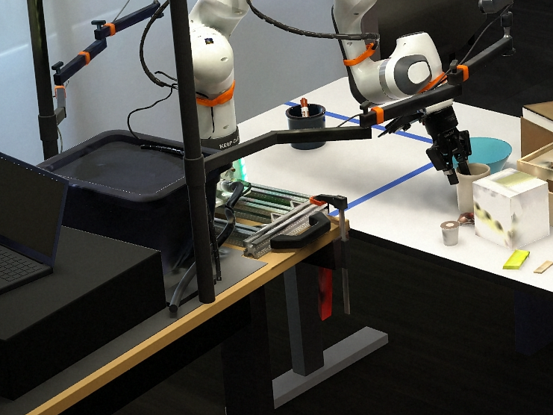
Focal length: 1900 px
Operator: Work out how far the small white cup at <449, 236> is from the camera's viewpoint. Use a full sentence.
Robot: The small white cup at <449, 236> sits 4.25 m from the camera.
Operator: Estimate how far from the lens point <250, 385> is. Tell me briefly.
Robot: The distance from the camera to point <250, 385> is 4.61 m.
Operator: Report the depth value at the yellow block at <522, 256>. Use a full sentence.
Robot: The distance from the camera to the yellow block at <522, 256> is 4.16 m.
Operator: How far does the white cube-shaped container at <505, 198> lie from the point of view of this shot? Use a full sentence.
Robot: Relative to the camera, the white cube-shaped container at <505, 198> sits at a depth of 4.17 m.
Operator: Which is more close to camera, point <142, 213> or point <421, 173>? Use a full sentence.
Robot: Comparing how far point <142, 213> and point <421, 173> are from the camera, the nearer is point <142, 213>.
Operator: Can you tell how far point <548, 202> is from the camera? Tell me briefly.
Robot: The camera is separated from point <548, 202> by 4.29 m.
